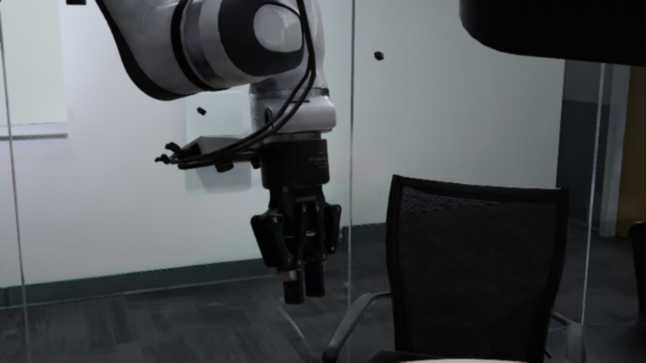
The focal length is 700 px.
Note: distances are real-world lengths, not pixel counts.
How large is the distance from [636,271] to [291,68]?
1.790m

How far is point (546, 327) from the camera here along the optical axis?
1759mm

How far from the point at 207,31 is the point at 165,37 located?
0.183 ft

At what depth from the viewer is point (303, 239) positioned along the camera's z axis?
2.457 feet

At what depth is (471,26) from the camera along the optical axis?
0.372 feet

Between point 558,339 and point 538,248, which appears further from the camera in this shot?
point 558,339

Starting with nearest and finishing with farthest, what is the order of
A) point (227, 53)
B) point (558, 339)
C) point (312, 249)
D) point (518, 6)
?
point (518, 6) < point (227, 53) < point (312, 249) < point (558, 339)

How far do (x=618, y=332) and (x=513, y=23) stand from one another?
2235 mm

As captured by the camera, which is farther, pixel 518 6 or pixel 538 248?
pixel 538 248

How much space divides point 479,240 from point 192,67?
4.301ft

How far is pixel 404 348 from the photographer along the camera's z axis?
6.361ft

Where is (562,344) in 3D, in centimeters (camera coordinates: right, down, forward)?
(68.5, 46.9, 201.9)

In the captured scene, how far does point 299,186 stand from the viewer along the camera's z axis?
738 millimetres

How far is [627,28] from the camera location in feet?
0.333

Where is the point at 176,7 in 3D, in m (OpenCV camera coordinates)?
(-0.142, -0.167, 0.680)

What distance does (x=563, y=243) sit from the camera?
1.729 meters

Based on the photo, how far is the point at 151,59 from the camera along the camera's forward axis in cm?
69.8
